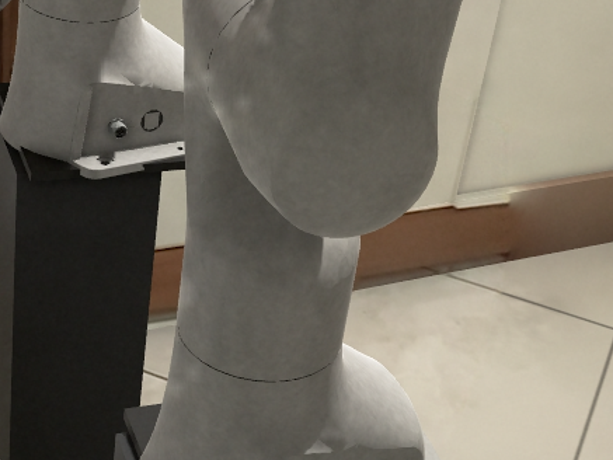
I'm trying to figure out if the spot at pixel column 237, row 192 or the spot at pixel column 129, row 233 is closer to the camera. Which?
The spot at pixel column 237, row 192
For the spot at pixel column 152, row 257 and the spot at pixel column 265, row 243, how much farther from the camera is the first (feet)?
Roughly 1.9 ft
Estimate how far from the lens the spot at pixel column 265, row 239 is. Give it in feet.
Roughly 2.8 ft
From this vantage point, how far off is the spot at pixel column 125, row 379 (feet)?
Roughly 4.9 ft
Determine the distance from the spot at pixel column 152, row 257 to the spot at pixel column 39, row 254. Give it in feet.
Roughly 0.4 ft
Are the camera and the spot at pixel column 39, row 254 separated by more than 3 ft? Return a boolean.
True
